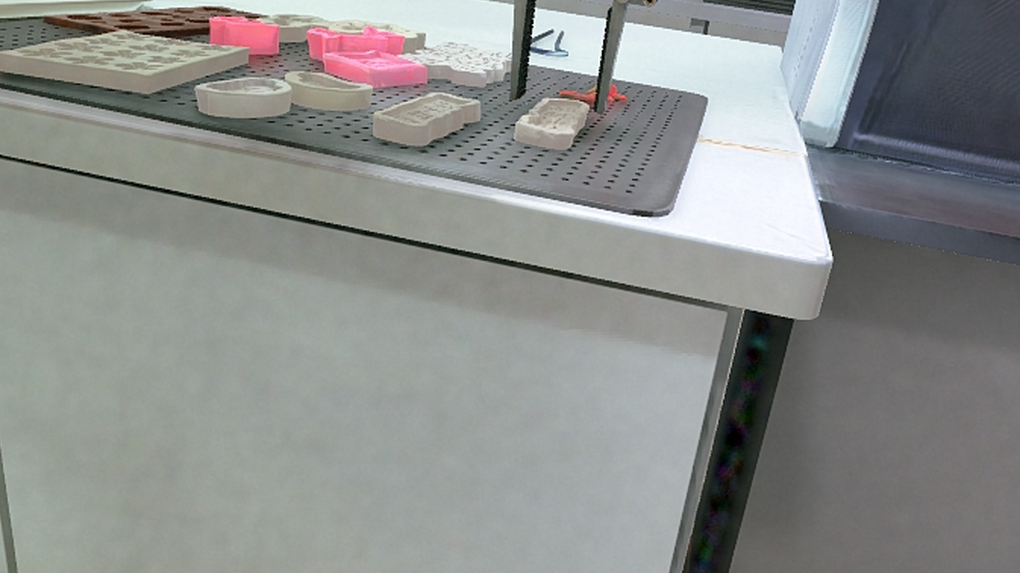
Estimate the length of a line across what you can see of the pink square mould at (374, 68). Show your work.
Real span ≈ 8.5 cm
Endpoints: (324, 68), (427, 68)
Span in the image = 427 − 324 = 103 px
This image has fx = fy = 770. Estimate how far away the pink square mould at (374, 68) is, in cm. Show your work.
Distance = focal length × real span ÷ span in the image = 770 × 8.5 ÷ 103 = 63.5 cm
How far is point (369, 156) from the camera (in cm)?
44.8
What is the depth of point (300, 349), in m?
0.538
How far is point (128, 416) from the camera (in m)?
0.591
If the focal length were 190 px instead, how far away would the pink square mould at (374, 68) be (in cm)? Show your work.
Distance = focal length × real span ÷ span in the image = 190 × 8.5 ÷ 103 = 15.7 cm
